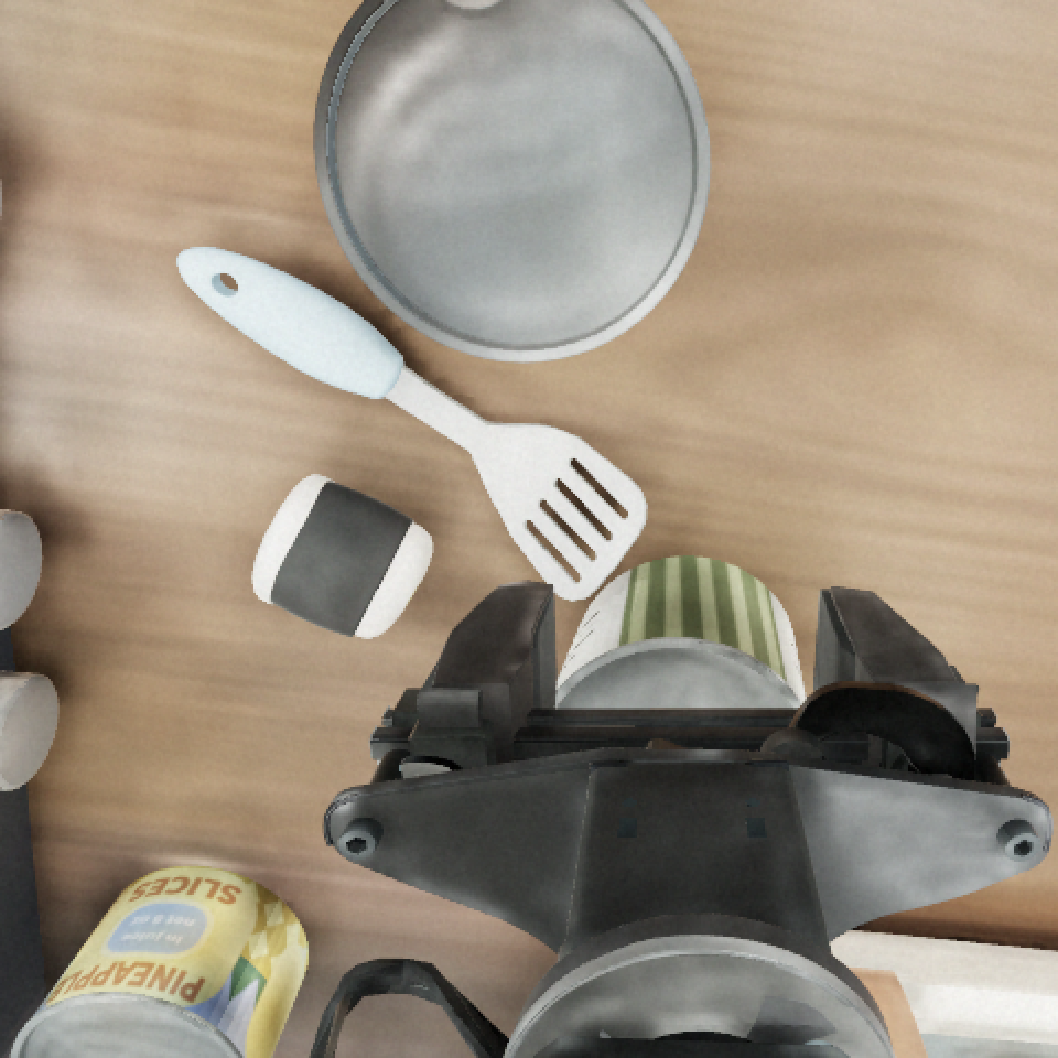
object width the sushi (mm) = 36
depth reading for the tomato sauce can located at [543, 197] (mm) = 160
